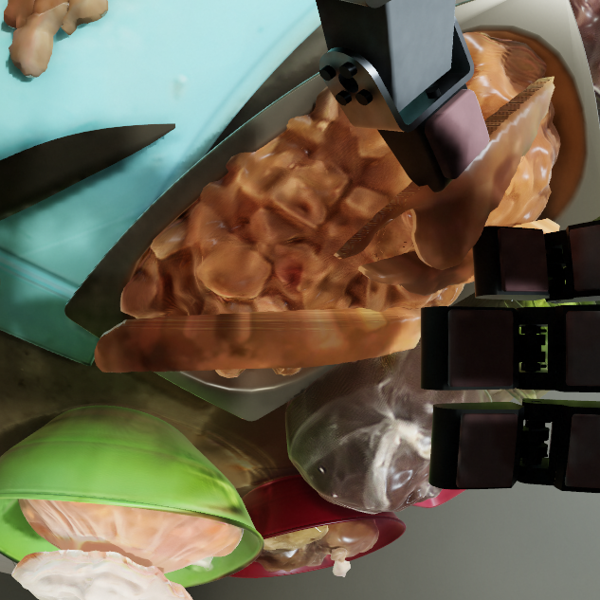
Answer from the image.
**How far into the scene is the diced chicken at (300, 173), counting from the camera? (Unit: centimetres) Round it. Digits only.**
16

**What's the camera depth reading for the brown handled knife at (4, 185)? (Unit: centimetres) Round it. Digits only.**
18

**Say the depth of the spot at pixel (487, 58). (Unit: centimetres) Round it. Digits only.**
14

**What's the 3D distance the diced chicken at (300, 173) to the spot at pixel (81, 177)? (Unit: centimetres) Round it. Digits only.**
14

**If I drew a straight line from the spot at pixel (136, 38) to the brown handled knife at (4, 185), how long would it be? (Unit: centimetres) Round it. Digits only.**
12

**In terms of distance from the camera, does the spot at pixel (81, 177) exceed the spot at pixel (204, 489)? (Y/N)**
N

